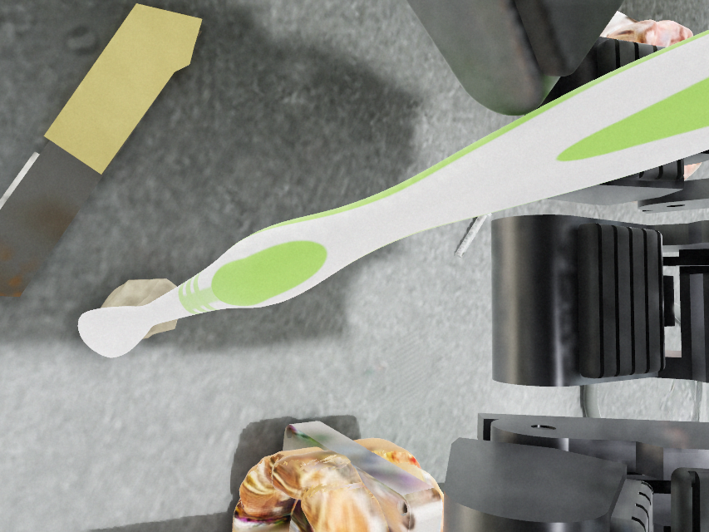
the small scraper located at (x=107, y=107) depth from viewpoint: 17.5 centimeters.
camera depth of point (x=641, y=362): 8.3 centimeters.
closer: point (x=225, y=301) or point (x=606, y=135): Point (x=606, y=135).
